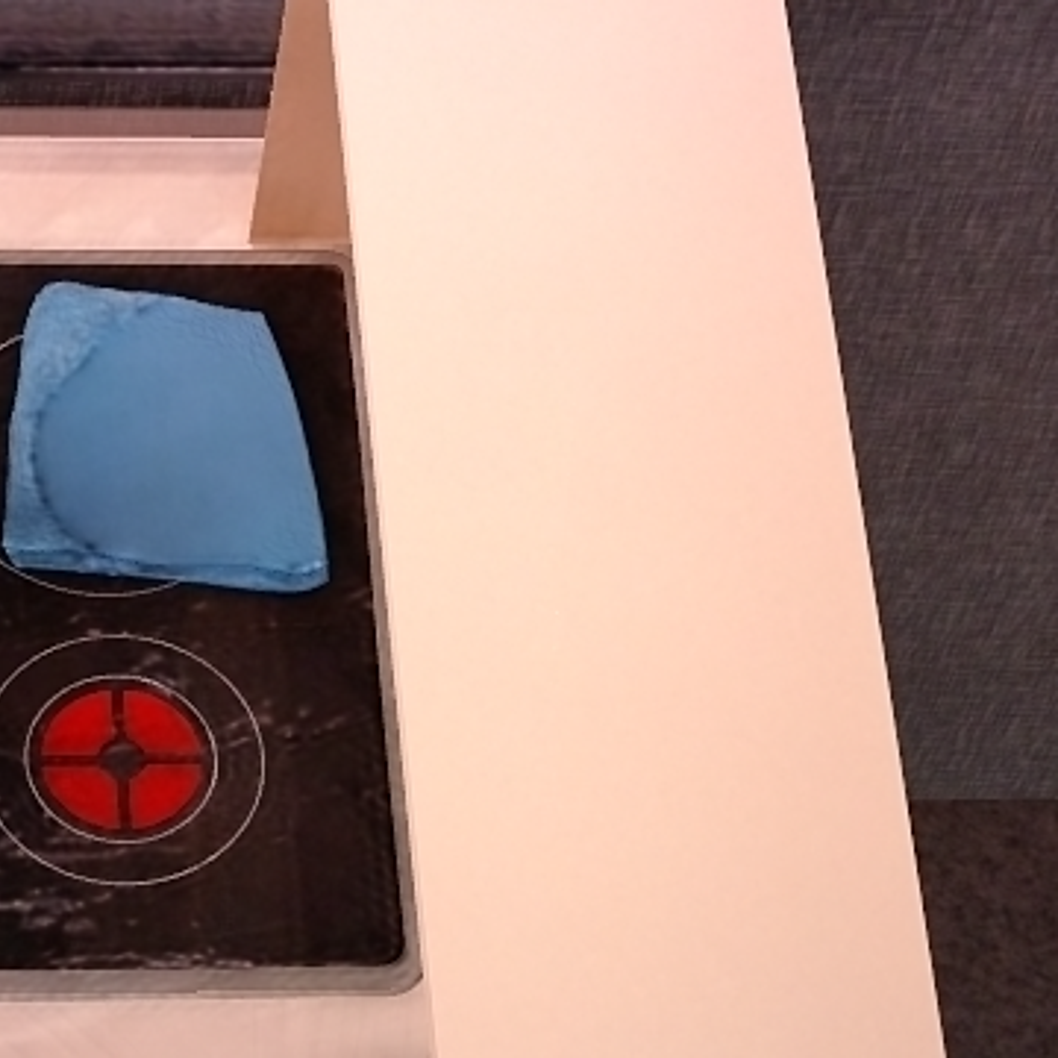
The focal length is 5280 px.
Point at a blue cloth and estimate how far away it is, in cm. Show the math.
Pixel: (119, 486)
Edges: (12, 421), (308, 450)
Apparent size = √((308 − 12)² + (450 − 421)²) = 297 px
Actual size ≈ 9.8 cm
Depth = focal length × actual size / apparent size = 5280 × 9.8 / 297 = 174.2 cm
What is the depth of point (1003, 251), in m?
2.045
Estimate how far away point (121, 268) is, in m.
1.776
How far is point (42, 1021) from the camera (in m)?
1.631
